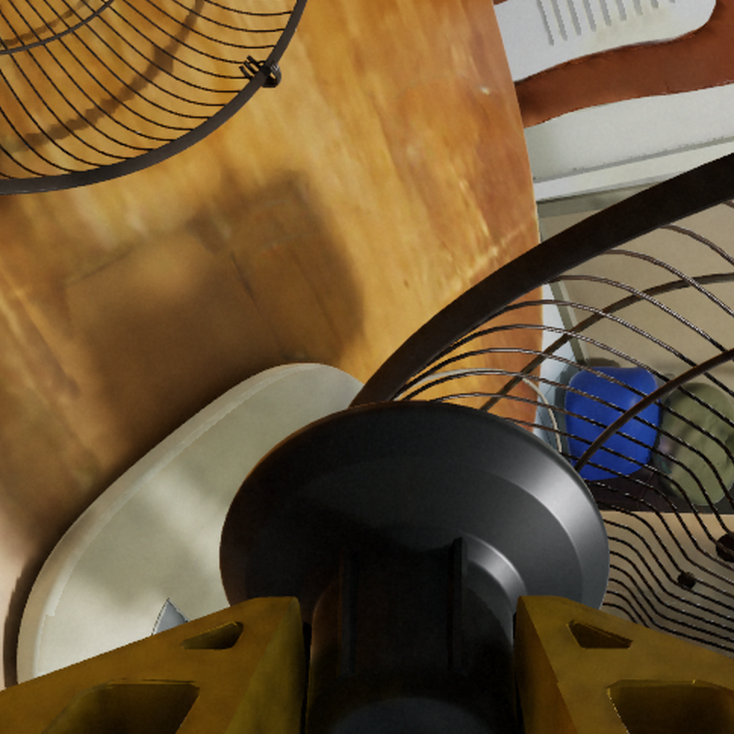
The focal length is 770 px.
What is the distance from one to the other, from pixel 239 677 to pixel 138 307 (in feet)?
1.179

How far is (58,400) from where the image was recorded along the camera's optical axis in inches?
14.83

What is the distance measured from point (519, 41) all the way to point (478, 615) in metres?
1.989

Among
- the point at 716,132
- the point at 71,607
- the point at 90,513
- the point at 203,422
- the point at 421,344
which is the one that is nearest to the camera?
the point at 421,344

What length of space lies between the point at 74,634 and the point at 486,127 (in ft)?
1.650

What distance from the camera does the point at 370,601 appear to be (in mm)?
93

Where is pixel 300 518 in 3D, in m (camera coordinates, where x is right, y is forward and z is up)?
(-0.009, 0.104, -0.020)

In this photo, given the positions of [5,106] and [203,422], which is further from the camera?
[203,422]

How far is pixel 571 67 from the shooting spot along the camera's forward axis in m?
0.689

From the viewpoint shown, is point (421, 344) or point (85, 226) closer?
point (421, 344)

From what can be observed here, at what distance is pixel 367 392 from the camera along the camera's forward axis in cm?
17.2

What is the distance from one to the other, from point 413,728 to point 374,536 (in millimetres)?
23

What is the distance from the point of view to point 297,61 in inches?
19.61

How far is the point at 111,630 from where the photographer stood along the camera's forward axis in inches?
13.93

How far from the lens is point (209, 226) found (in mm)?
444

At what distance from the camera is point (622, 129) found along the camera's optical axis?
73.70 inches

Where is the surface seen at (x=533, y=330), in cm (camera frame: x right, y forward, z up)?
(15.2, 70.3, 3.3)

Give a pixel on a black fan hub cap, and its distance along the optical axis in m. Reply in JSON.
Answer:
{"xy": [360, 500], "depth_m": 0.101}
